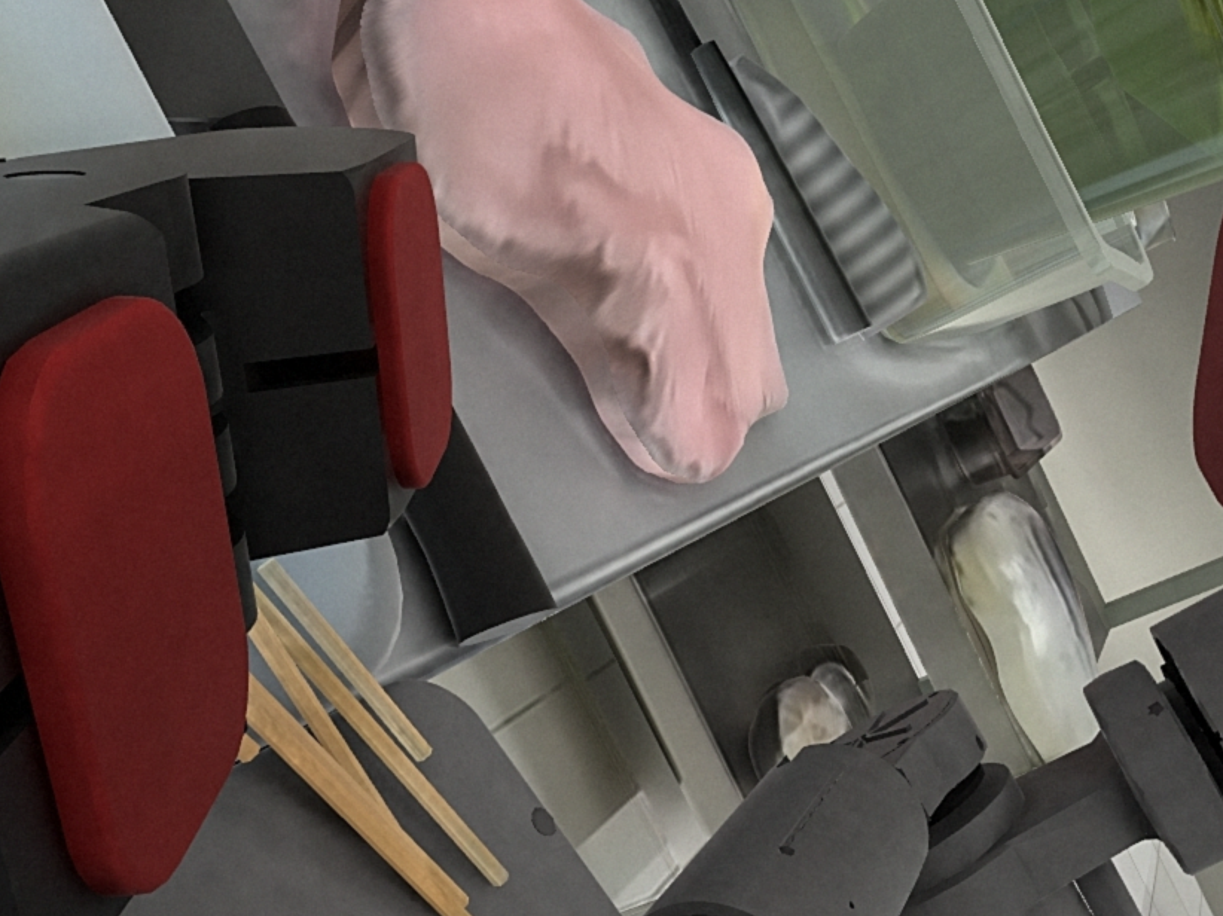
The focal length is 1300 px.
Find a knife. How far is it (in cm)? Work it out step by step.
Location: (851, 318)
Edge pixels: (703, 44), (853, 335)
Size in the image = √((853 - 703)² + (335 - 44)²) = 327 px
Actual size ≈ 13.0 cm
Distance = focal length · actual size / size in the image = 1300 · 13.0 / 327 = 51.7 cm
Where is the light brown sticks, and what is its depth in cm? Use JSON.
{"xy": [368, 802], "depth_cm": 18.0}
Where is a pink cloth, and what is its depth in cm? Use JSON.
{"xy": [522, 174], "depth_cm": 30.8}
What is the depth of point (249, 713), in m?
0.167
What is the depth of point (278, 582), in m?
0.180
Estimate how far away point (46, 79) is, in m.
0.184
